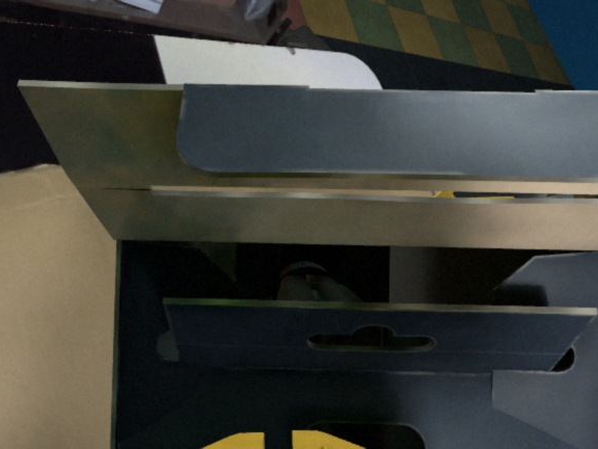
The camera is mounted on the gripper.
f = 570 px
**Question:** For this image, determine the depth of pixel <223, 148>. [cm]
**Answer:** 8.2 cm

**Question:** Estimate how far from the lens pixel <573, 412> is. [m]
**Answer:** 0.146 m

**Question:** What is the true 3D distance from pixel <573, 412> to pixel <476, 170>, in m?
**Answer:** 0.096 m

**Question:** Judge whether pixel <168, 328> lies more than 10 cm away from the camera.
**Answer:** Yes

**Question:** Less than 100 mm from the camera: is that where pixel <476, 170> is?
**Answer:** Yes

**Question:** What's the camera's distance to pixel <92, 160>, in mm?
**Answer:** 104 mm

